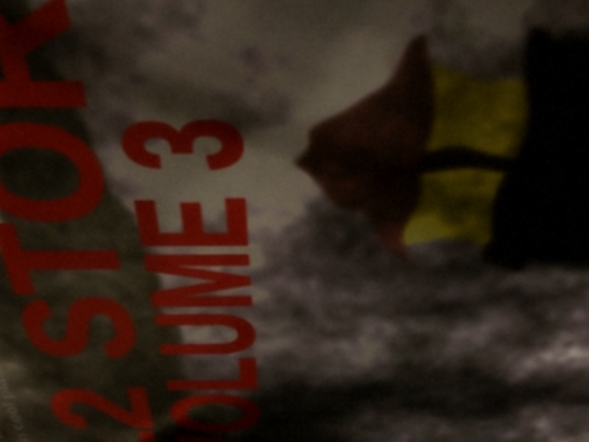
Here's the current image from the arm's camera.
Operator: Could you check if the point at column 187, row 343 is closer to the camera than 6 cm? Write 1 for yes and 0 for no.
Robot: 0
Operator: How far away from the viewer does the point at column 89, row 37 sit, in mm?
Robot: 76 mm
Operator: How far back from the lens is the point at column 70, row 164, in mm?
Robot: 84 mm
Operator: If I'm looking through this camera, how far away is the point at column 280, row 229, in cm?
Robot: 9 cm
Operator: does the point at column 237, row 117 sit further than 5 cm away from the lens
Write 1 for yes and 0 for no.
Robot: 1
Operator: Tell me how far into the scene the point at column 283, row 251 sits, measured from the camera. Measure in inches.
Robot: 4 in
